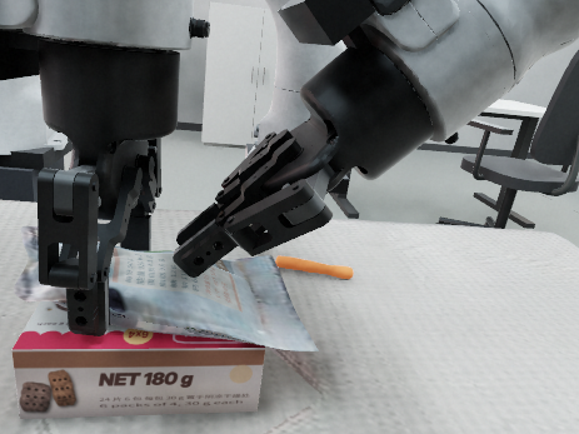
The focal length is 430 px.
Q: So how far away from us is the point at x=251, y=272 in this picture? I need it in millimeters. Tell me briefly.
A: 345 mm.
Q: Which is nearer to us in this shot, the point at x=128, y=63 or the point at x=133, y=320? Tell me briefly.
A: Should be the point at x=128, y=63.
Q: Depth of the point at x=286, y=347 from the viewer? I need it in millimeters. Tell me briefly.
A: Depth: 266 mm.
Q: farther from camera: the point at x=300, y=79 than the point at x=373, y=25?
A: Yep
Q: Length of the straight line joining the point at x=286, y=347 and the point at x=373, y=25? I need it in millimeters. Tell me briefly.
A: Approximately 192 mm.
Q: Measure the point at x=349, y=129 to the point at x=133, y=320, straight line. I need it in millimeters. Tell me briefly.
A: That's roughly 169 mm.
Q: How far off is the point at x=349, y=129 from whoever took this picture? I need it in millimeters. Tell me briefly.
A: The camera is 237 mm from the point at x=349, y=129.
